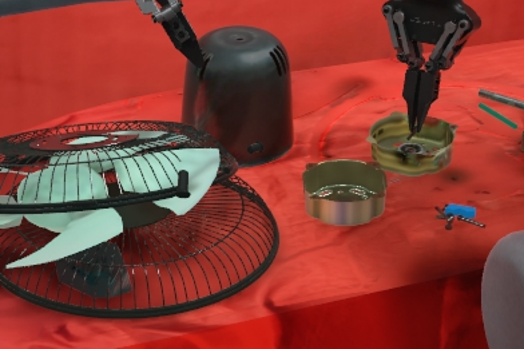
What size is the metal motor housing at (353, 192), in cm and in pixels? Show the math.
Actual size: about 7.6 cm
Opposite edges: (303, 192), (386, 192)
Size in pixels = 386 - 303 = 83 px
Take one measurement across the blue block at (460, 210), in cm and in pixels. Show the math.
Actual size: about 2.8 cm
Opposite edges: (445, 208), (475, 213)
Size in pixels = sqrt((475 - 445)^2 + (213 - 208)^2) = 30 px
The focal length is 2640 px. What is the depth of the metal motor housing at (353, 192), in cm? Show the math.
Distance = focal length * actual size / size in pixels = 2640 * 7.6 / 83 = 241.7 cm
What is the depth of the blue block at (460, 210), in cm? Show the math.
Distance = focal length * actual size / size in pixels = 2640 * 2.8 / 30 = 246.4 cm
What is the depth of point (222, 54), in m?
2.494
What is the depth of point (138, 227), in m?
2.342
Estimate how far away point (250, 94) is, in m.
2.493
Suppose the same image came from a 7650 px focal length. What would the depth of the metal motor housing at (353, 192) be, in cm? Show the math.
Distance = focal length * actual size / size in pixels = 7650 * 7.6 / 83 = 700.5 cm
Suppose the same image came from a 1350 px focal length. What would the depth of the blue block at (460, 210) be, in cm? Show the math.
Distance = focal length * actual size / size in pixels = 1350 * 2.8 / 30 = 126.0 cm
